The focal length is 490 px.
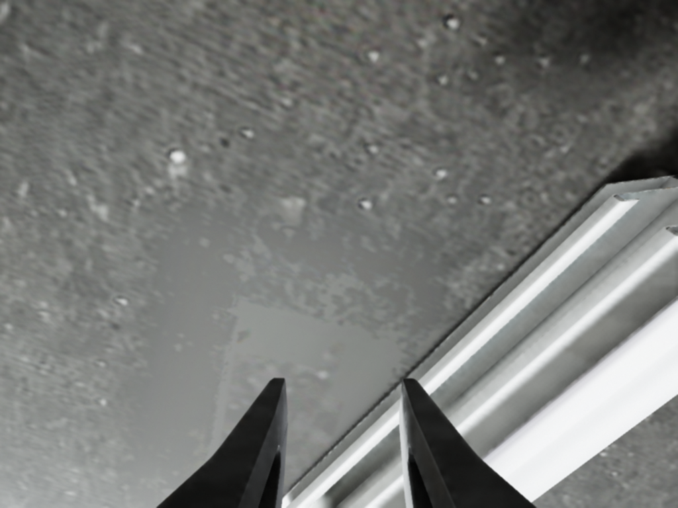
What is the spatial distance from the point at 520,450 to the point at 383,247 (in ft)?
0.31

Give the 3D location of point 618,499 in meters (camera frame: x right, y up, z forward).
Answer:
(0.157, -0.138, 0.274)

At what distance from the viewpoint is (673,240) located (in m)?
0.15

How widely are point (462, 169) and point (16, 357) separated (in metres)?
0.23

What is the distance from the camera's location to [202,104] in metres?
0.18

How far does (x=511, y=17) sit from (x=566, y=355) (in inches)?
4.71

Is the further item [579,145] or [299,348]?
[299,348]

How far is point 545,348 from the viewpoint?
167mm

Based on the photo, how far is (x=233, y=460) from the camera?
79mm

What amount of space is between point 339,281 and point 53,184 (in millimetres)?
125

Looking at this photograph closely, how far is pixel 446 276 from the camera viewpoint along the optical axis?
0.21m

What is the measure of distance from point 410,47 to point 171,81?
0.09 metres

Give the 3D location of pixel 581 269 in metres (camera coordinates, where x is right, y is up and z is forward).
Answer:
(0.098, -0.006, 0.197)

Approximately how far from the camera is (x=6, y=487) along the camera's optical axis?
0.896 feet

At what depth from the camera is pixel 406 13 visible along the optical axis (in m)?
0.17

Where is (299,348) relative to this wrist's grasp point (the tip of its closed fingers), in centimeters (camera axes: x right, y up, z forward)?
(-2.0, -1.1, 11.5)

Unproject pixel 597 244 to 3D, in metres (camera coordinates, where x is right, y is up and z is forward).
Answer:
(0.102, 0.004, 0.192)

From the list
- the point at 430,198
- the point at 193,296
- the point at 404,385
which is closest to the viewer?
the point at 404,385

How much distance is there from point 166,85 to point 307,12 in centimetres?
5.9

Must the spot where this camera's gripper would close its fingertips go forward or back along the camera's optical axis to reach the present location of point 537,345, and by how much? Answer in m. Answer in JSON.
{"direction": "forward", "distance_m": 0.055}

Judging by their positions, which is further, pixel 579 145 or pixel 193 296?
pixel 193 296

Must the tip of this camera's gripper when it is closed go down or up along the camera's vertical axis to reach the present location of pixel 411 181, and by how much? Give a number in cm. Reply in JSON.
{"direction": "up", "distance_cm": 6.4}

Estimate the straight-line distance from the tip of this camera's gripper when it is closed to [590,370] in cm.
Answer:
8.0

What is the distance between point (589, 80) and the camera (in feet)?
0.59

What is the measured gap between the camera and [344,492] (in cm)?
25.2

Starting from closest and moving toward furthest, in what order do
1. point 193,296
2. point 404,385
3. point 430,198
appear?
1. point 404,385
2. point 430,198
3. point 193,296
